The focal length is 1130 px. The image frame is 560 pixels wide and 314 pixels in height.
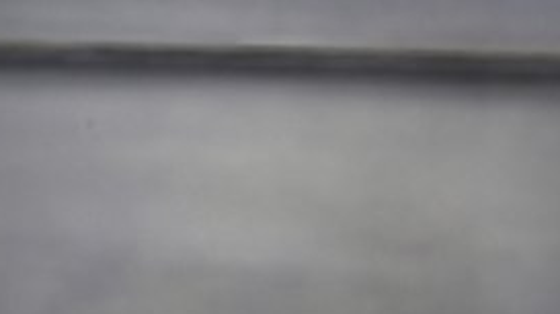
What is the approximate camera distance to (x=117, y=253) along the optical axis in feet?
0.491

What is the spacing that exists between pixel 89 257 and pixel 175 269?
0.011 meters

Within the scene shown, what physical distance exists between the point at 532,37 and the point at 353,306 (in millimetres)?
42

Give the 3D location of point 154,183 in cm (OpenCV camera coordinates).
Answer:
(-1.7, 0.4, 15.0)

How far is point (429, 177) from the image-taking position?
0.150 metres

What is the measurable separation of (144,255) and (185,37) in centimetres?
3.0

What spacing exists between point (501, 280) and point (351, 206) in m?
0.022

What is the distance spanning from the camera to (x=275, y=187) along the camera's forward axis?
0.150 metres

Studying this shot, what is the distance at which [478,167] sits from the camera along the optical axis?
0.150 meters

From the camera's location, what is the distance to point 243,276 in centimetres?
15.0

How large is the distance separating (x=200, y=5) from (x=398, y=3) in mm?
25

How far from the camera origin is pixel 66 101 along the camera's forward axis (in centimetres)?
15.0

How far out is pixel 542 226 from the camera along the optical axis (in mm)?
150

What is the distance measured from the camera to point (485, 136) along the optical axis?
0.150 metres

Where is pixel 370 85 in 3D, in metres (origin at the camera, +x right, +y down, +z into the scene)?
(0.012, -0.010, 0.150)

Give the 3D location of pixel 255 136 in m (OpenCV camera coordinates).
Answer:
(-0.003, -0.003, 0.150)

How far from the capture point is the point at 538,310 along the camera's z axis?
15.0 cm

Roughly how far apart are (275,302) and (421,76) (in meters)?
0.035
